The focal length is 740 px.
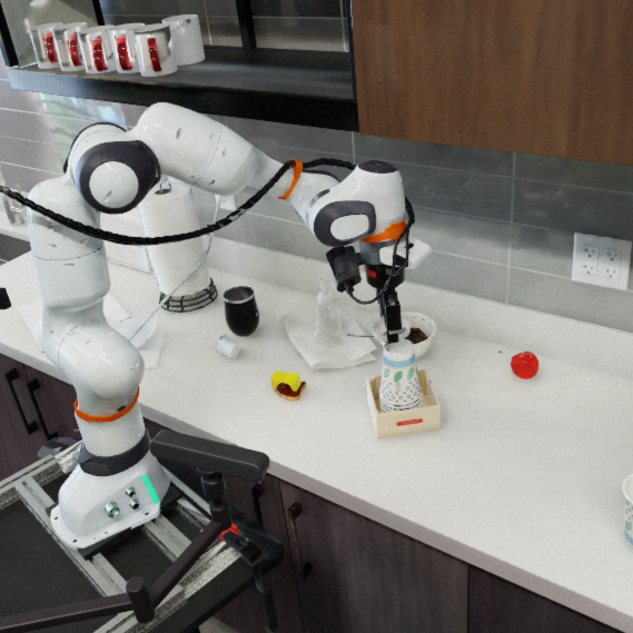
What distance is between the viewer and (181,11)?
1.88 metres

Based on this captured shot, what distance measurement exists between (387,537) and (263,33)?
1176mm

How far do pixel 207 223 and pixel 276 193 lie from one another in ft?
2.98

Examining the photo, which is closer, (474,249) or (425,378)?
(425,378)

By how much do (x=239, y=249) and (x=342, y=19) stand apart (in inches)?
29.88

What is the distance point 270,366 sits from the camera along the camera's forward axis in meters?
1.79

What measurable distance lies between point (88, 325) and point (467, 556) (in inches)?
29.94

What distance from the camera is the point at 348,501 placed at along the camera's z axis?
1409 mm

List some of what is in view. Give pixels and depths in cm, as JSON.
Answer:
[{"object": "black tumbler", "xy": [247, 324], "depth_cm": 187.6}, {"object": "mug", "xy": [161, 51], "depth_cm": 161.0}]

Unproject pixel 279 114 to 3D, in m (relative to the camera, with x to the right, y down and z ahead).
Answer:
(-0.070, -0.383, 1.408)

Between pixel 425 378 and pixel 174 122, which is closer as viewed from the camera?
pixel 174 122

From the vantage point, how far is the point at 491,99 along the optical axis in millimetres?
1139

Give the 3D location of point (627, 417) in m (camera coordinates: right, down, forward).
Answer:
(0.631, 0.205, 1.504)

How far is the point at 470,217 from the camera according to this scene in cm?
167.0

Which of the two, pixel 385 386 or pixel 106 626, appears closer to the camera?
pixel 106 626

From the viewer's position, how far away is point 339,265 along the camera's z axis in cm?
136.8

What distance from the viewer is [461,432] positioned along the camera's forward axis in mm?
1517

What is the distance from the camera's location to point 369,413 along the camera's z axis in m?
1.60
